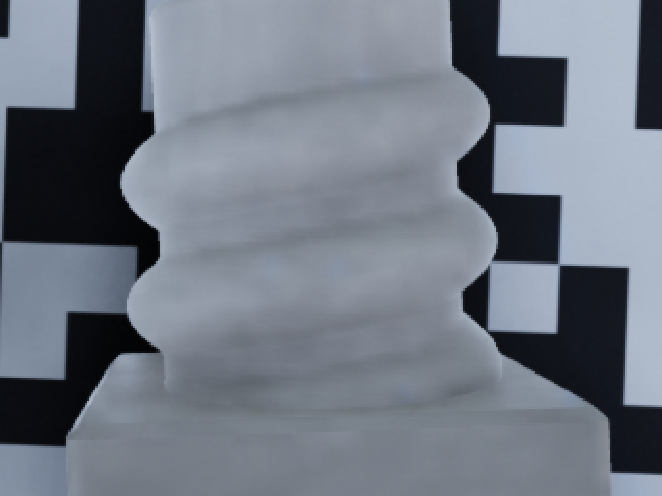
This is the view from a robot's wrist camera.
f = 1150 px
true distance the spot at (625, 441) to the spot at (171, 320): 0.05 metres
the spot at (243, 299) depth: 0.07 metres
range to the spot at (426, 79): 0.07 metres
depth reading for the spot at (48, 96): 0.10 metres
3D dist the spot at (173, 274) to the spot at (542, 401): 0.02 metres
